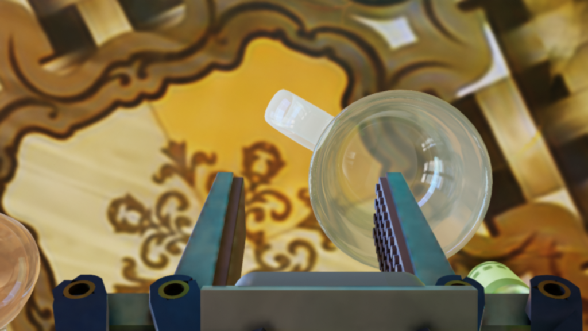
Prompt: How far away from the viewer does pixel (x=274, y=291) sit in mm?
Response: 62 millimeters.

Prompt: Is pixel (x=378, y=252) more distant from the camera than 300 millimeters? Return a boolean.
Response: False

Prompt: Determine whether pixel (x=86, y=324) or pixel (x=390, y=277) is closer to the camera.
Response: Pixel (x=390, y=277).

Prompt: What's the distance to pixel (x=380, y=284) from the camera position in mm?
Response: 72 millimeters.

Prompt: Is it the case that pixel (x=554, y=319) is closer to the camera than pixel (x=399, y=238)? Return a boolean.
Response: True

Prompt: distance from pixel (x=380, y=284) to pixel (x=86, y=324) in mm?
Response: 66 millimeters.

